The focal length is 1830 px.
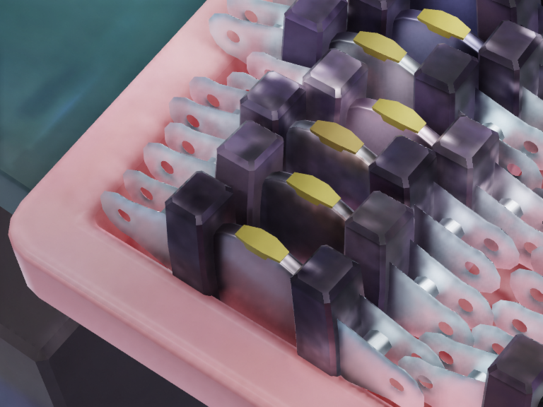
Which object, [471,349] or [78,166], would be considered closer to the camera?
[471,349]

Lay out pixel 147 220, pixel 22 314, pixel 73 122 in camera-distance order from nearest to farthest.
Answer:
pixel 147 220 < pixel 73 122 < pixel 22 314

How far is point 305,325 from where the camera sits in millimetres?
504

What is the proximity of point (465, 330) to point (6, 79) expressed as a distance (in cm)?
20.3

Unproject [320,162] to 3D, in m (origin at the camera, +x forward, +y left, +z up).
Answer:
(0.530, -0.014, 0.012)

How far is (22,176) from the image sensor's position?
0.603m

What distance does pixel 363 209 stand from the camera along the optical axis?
504 mm

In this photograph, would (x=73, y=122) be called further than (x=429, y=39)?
Yes

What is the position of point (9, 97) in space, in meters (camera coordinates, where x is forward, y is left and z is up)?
(0.620, 0.089, 0.036)

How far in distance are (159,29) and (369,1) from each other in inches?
4.30

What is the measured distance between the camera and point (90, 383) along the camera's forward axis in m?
1.038

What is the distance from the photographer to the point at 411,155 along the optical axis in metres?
0.510

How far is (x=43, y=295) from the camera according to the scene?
0.561m

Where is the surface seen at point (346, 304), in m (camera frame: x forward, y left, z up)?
(0.497, -0.020, -0.027)

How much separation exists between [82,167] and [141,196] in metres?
0.024

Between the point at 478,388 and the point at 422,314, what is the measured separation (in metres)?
0.033

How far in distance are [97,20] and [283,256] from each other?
165 mm

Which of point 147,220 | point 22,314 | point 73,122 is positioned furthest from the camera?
point 22,314

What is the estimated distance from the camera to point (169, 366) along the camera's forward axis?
0.535m

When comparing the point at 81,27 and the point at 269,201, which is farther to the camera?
the point at 81,27

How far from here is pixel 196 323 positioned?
527 mm

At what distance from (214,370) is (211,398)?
0.67 inches

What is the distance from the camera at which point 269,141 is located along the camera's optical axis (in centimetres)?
52.0
